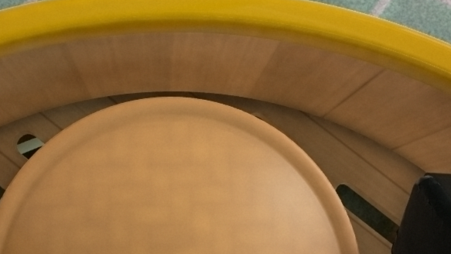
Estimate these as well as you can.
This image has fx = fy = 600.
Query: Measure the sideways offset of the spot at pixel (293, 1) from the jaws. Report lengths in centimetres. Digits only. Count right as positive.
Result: 1.5
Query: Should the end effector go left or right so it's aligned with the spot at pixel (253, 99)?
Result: right
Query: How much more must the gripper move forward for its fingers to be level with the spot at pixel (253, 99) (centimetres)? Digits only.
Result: 4.7
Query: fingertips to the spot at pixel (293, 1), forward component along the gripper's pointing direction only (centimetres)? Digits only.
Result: 1.7
